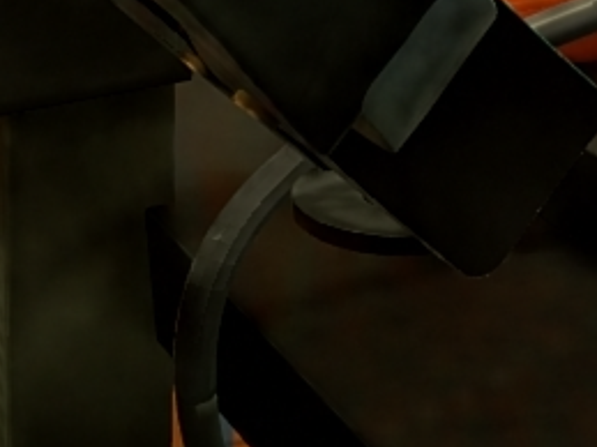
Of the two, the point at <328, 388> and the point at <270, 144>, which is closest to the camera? The point at <328, 388>
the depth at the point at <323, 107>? 25.5 cm
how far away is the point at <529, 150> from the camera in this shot 30.7 cm
